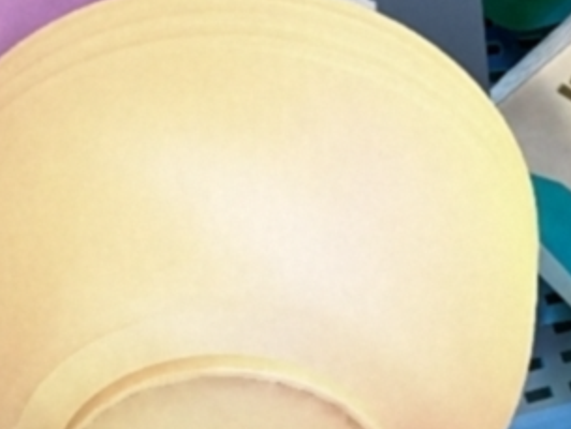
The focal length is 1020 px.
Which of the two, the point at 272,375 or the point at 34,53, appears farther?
the point at 34,53

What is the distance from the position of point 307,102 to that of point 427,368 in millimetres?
42

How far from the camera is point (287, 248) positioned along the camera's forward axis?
137 mm

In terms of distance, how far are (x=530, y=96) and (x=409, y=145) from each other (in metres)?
0.061

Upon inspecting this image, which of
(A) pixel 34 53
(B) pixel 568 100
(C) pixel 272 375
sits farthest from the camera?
(B) pixel 568 100

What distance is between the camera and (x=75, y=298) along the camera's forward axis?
13.8 centimetres

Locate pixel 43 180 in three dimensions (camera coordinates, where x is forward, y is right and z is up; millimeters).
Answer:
(144, -34, 5)

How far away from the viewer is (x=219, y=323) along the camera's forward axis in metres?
0.136

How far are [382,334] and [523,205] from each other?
0.046 metres

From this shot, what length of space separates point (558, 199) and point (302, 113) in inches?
3.85

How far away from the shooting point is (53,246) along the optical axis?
0.140 meters

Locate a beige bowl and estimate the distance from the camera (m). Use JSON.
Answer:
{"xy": [161, 180], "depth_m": 0.139}

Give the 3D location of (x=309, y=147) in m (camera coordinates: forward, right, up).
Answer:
(0.142, 0.003, 0.009)

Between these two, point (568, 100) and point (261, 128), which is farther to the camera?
point (568, 100)

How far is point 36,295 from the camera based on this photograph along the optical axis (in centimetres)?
14.0

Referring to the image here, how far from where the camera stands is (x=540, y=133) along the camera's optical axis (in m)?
0.210

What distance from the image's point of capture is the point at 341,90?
5.91 inches

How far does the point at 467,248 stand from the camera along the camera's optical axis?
5.93 inches
